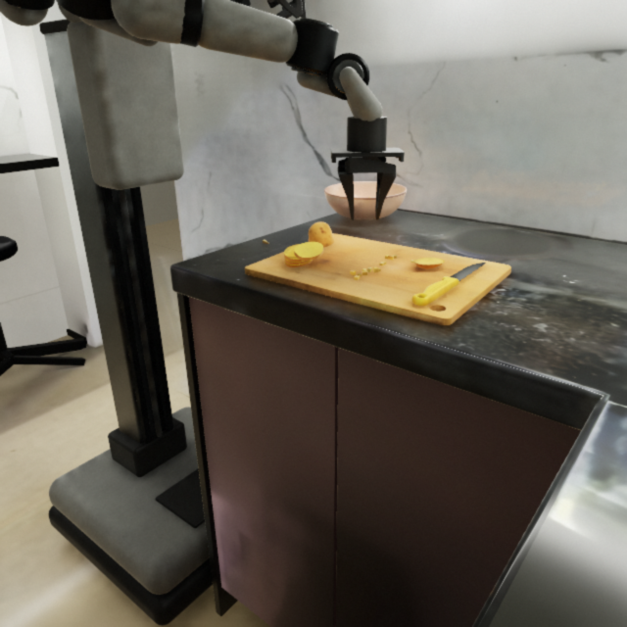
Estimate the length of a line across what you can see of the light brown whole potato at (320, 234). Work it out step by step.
Physical size ≈ 4.2 cm
Edge pixels: (308, 234), (332, 234)
Apparent size = 332 - 308 = 24 px
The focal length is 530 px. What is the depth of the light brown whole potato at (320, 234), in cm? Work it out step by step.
Distance = focal length · physical size / apparent size = 530 · 4.2 / 24 = 92.8 cm
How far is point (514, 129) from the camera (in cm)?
97.5
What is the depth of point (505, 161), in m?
1.003
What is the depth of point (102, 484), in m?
1.331
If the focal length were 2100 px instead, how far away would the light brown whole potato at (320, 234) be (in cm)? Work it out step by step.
Distance = focal length · physical size / apparent size = 2100 · 4.2 / 24 = 367.5 cm
